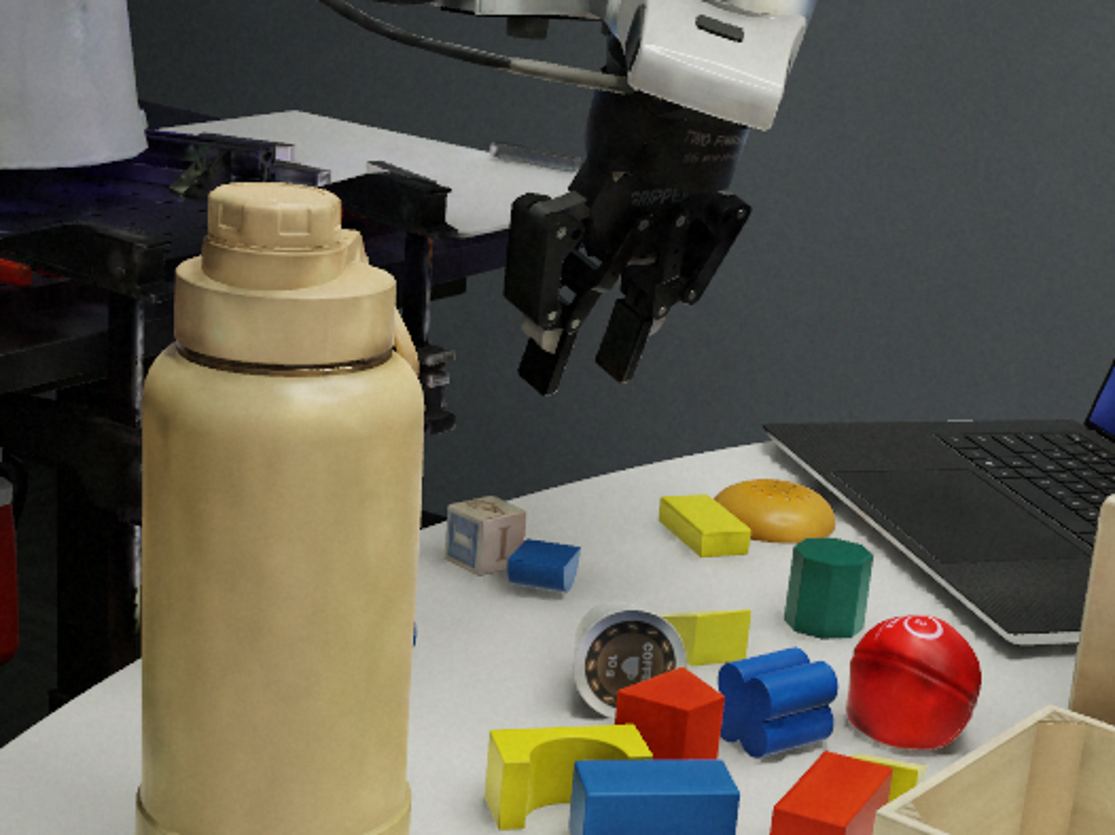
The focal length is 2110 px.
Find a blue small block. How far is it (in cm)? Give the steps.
Location: (522, 569)
Edges: (507, 559), (576, 570)
Size in pixels = √((576 - 507)² + (570 - 559)²) = 70 px
Physical size ≈ 3.7 cm
Distance from the camera = focal length × physical size / size in pixels = 2110 × 3.7 / 70 = 111.5 cm
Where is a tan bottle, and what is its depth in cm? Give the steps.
Location: (263, 681)
Edges: (142, 655), (411, 661)
Size in pixels = √((411 - 142)² + (661 - 655)²) = 269 px
Physical size ≈ 8.7 cm
Distance from the camera = focal length × physical size / size in pixels = 2110 × 8.7 / 269 = 68.2 cm
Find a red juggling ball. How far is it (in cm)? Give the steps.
Location: (935, 702)
Edges: (908, 747), (922, 615)
Size in pixels = √((922 - 908)² + (747 - 615)²) = 133 px
Physical size ≈ 5.9 cm
Distance from the camera = focal length × physical size / size in pixels = 2110 × 5.9 / 133 = 93.6 cm
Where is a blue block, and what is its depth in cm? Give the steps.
Location: (798, 694)
Edges: (765, 652), (789, 750)
Size in pixels = √((789 - 765)² + (750 - 652)²) = 101 px
Physical size ≈ 4.4 cm
Distance from the camera = focal length × physical size / size in pixels = 2110 × 4.4 / 101 = 91.9 cm
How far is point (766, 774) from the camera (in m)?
0.89
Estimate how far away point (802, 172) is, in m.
2.56
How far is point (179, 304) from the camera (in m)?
0.66
